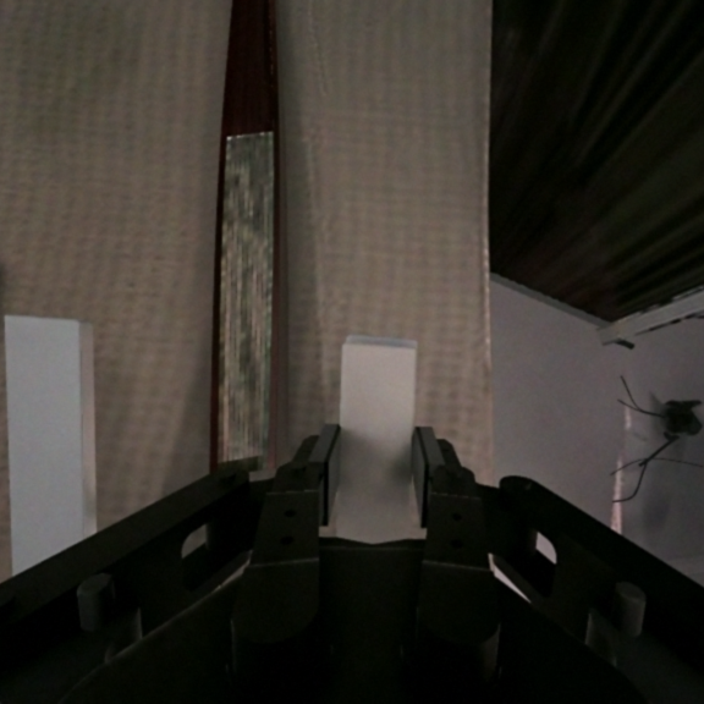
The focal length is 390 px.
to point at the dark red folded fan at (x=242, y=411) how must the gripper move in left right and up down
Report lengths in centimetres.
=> 6.7 cm left and 0.5 cm up
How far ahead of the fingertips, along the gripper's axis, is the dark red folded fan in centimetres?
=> about 4.0 cm
